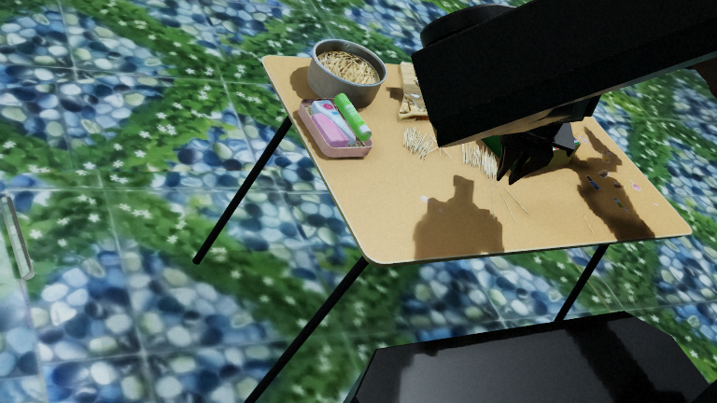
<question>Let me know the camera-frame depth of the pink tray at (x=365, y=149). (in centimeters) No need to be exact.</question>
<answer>108</answer>
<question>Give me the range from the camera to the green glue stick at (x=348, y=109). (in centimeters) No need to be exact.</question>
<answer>110</answer>
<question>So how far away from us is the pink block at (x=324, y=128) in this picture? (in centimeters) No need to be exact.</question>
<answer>106</answer>
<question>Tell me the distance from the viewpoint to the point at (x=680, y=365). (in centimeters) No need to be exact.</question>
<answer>124</answer>
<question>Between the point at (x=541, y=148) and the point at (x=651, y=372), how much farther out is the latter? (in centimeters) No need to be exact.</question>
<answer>19</answer>
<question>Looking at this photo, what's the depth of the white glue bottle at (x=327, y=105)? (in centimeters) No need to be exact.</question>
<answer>111</answer>
